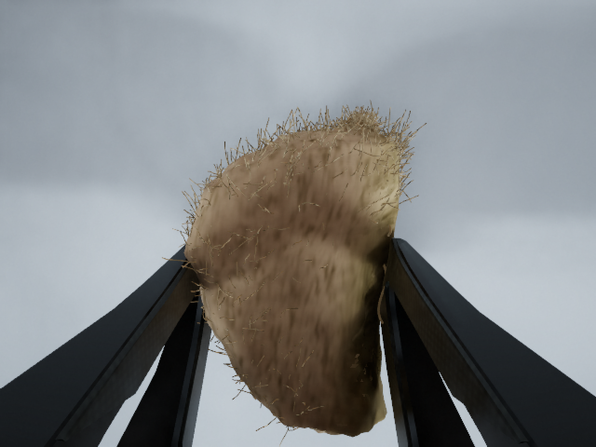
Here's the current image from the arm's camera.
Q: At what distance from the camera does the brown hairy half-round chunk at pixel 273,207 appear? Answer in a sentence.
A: The brown hairy half-round chunk at pixel 273,207 has a depth from the camera of 7.7 centimeters.
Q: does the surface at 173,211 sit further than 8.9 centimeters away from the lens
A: yes
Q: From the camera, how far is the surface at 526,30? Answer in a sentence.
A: The surface at 526,30 appears at a camera distance of 12.5 centimeters.
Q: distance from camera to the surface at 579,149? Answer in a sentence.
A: The depth of the surface at 579,149 is 14.0 centimeters.
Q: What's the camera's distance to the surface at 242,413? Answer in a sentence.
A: From where the picture was taken, the surface at 242,413 is about 19.9 centimeters away.
